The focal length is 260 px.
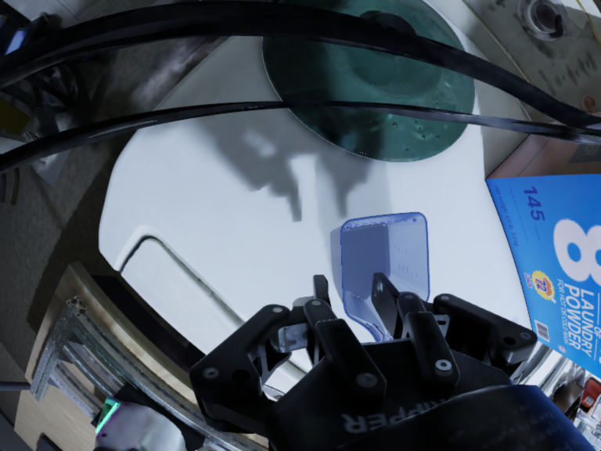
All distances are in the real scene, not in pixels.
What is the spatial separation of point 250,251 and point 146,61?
1.484 meters

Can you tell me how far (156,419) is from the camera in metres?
0.287

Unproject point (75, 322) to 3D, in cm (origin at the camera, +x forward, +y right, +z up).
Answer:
(29.5, -37.7, -16.2)

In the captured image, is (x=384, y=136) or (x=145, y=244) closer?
(x=384, y=136)

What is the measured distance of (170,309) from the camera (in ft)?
0.906

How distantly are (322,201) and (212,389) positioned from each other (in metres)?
0.180

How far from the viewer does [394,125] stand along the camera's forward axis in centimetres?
21.2

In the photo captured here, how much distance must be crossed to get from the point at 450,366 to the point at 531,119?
0.381 metres

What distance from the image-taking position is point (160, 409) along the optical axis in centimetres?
31.6

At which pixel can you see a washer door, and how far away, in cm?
[210, 316], 24.4 cm

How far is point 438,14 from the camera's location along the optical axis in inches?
8.35

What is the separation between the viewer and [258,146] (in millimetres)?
217

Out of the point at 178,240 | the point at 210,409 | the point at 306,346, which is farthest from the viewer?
the point at 178,240

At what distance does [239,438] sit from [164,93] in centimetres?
141.7

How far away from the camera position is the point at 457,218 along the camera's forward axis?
0.236 m

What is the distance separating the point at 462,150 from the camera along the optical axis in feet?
0.760

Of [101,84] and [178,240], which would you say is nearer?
[178,240]

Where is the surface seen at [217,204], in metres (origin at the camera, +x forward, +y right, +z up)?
(0.218, -0.073, 0.018)
